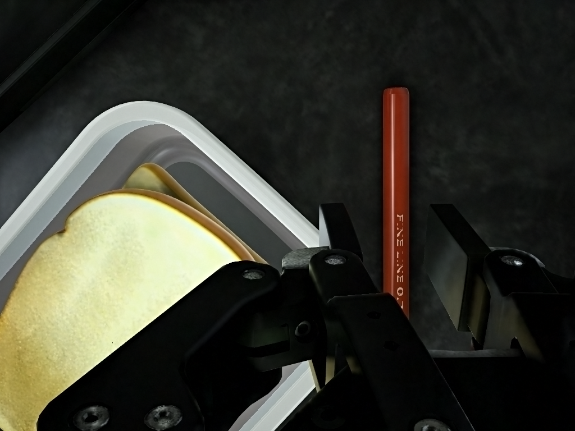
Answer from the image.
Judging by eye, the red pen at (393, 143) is 26.2 centimetres from the camera.
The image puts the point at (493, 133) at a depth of 26.9 centimetres.
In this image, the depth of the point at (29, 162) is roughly 29.0 centimetres.
